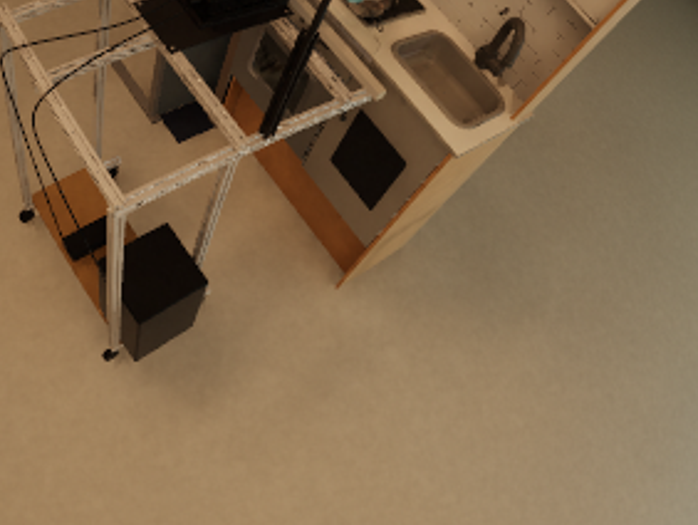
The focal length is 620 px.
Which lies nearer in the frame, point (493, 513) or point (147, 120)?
point (493, 513)

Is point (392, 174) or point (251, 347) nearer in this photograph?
point (392, 174)

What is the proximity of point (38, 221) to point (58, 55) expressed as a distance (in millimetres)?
594

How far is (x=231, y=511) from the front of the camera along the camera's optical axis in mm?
1355

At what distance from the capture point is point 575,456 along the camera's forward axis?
1758mm

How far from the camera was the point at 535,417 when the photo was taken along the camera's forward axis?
1.768m

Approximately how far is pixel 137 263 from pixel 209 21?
488mm

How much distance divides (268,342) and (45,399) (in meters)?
0.584

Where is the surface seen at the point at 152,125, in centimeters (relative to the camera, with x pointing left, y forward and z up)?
(57.9, 173.2, 40.9)

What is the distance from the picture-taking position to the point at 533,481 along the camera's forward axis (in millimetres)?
1670

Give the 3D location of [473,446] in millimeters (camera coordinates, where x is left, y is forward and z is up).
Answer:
(-350, 1653, -516)

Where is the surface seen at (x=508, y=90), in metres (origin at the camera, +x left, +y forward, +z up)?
(-0.346, 1.291, 0.381)

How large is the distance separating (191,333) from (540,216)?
4.253ft

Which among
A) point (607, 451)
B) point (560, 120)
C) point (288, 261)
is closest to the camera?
point (288, 261)

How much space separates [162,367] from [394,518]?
70.1 centimetres

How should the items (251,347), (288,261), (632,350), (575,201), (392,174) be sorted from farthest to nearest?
(575,201) > (632,350) > (288,261) > (251,347) > (392,174)

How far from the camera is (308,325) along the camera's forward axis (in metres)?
1.637

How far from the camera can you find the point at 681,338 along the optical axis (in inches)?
85.47

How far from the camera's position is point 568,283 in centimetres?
205.0

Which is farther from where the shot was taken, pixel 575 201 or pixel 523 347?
pixel 575 201

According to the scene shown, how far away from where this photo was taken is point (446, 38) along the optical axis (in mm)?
1288

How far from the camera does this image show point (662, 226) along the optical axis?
2412mm

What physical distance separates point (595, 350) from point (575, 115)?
1088 mm
